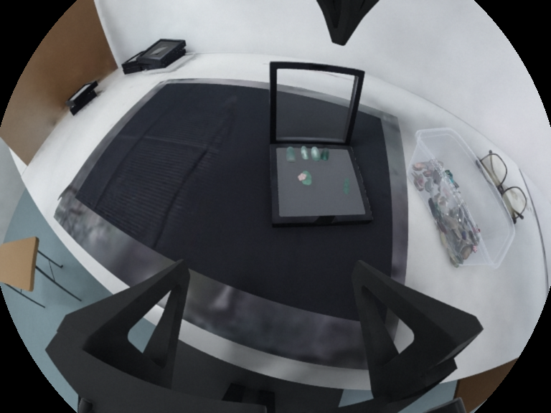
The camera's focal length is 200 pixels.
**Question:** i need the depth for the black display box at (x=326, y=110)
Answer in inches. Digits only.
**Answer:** 7.0

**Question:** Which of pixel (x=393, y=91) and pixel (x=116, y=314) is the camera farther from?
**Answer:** pixel (x=393, y=91)

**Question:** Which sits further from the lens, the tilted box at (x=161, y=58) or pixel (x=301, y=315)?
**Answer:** tilted box at (x=161, y=58)

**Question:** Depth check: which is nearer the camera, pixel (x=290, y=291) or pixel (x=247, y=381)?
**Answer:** pixel (x=290, y=291)

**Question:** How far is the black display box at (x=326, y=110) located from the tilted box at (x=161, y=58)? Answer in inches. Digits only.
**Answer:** 15.6

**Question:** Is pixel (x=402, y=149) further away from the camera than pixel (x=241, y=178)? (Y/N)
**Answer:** Y

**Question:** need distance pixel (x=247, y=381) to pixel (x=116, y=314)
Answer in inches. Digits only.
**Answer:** 26.2

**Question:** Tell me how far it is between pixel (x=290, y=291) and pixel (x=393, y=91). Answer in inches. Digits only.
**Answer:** 16.1

